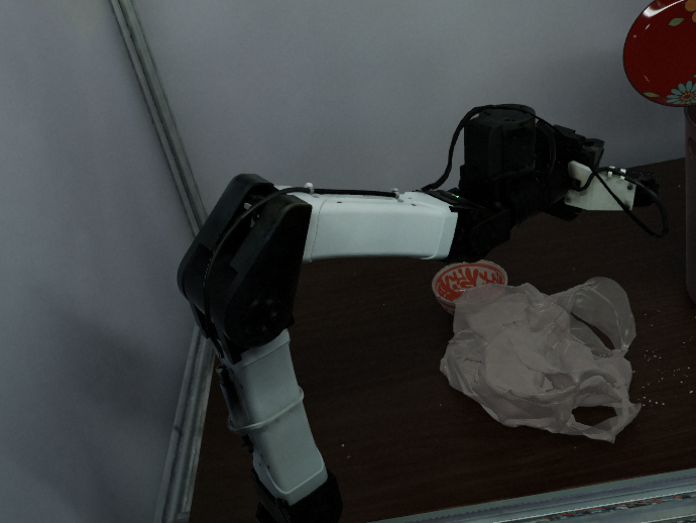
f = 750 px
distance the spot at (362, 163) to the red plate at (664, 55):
63.4 centimetres
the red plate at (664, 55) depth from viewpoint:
91.2 centimetres
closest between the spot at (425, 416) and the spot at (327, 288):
the spot at (425, 416)
